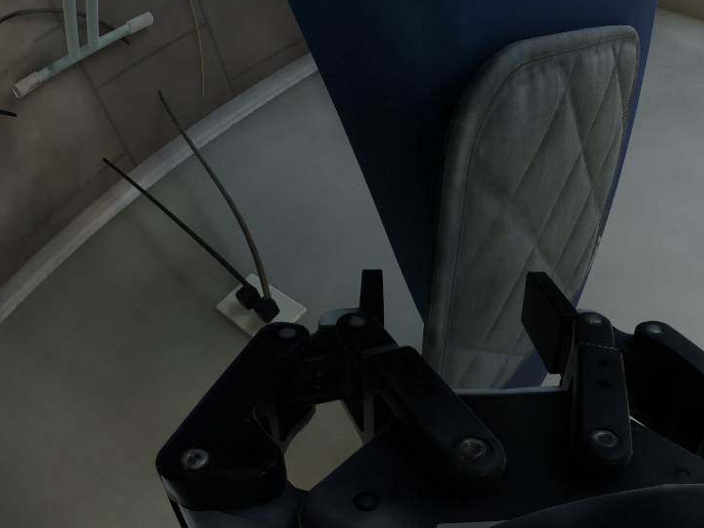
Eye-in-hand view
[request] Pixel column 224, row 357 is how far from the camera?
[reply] roughly 0.562 m
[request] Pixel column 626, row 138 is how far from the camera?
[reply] roughly 0.306 m
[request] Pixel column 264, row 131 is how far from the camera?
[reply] roughly 0.935 m
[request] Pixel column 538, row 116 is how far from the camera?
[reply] roughly 0.137 m
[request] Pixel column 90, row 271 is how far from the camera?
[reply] roughly 0.750 m
